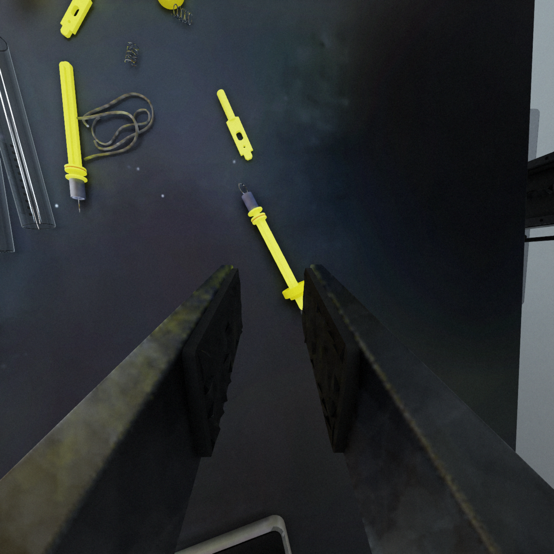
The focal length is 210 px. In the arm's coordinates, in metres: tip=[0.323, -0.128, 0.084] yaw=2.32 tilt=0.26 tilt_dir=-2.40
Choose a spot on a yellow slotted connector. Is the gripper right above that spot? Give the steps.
Yellow slotted connector: at (69, 20)
Going straight down, the gripper lands at: (271, 276)
Error right in the image ≈ -0.157 m
Error up in the image ≈ 0.204 m
Image right, in the arm's axes = (cos(yaw), sin(yaw)) = (cos(2.32), sin(2.32)) = (-0.681, 0.732)
Image up, in the arm's axes = (-sin(yaw), cos(yaw)) = (-0.732, -0.681)
Move = error right * image right + error up * image up = -0.157 * (-0.681, 0.732) + 0.204 * (-0.732, -0.681) = (-0.042, -0.254) m
Target = tip + move = (0.323, -0.128) + (-0.042, -0.254) = (0.281, -0.382) m
Length of the move = sqrt((-0.042)^2 + (-0.254)^2) = 0.257 m
Lined up (within 0.02 m)? 0.257 >= 0.02, so no
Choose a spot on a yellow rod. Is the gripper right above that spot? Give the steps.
Yellow rod: at (68, 78)
Going straight down, the gripper lands at: (271, 276)
Error right in the image ≈ -0.161 m
Error up in the image ≈ 0.160 m
Image right, in the arm's axes = (cos(yaw), sin(yaw)) = (cos(2.32), sin(2.32)) = (-0.681, 0.732)
Image up, in the arm's axes = (-sin(yaw), cos(yaw)) = (-0.732, -0.681)
Move = error right * image right + error up * image up = -0.161 * (-0.681, 0.732) + 0.160 * (-0.732, -0.681) = (-0.007, -0.227) m
Target = tip + move = (0.323, -0.128) + (-0.007, -0.227) = (0.316, -0.355) m
Length of the move = sqrt((-0.007)^2 + (-0.227)^2) = 0.227 m
Lined up (within 0.02 m)? 0.227 >= 0.02, so no
